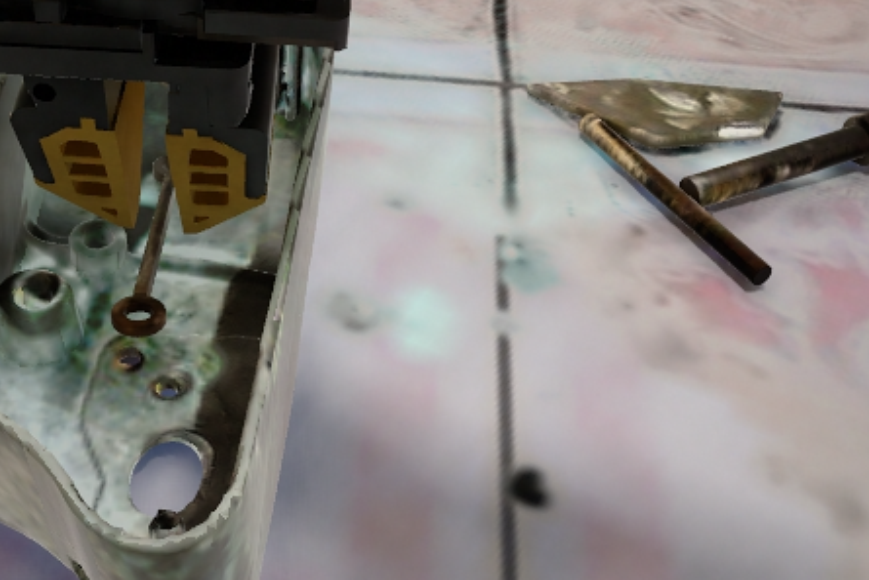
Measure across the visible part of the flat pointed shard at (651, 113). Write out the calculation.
Physical size ≈ 8.0 cm
Edges: (550, 104), (769, 124)
Size in pixels = √((769 - 550)² + (124 - 104)²) = 220 px
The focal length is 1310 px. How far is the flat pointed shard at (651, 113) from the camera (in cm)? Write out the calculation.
Depth = focal length × physical size / size in pixels = 1310 × 8.0 / 220 = 47.6 cm
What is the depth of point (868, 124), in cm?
46.8
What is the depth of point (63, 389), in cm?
36.6
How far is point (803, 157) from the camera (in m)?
0.460
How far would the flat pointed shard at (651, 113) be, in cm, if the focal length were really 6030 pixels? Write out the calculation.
Depth = focal length × physical size / size in pixels = 6030 × 8.0 / 220 = 219.3 cm
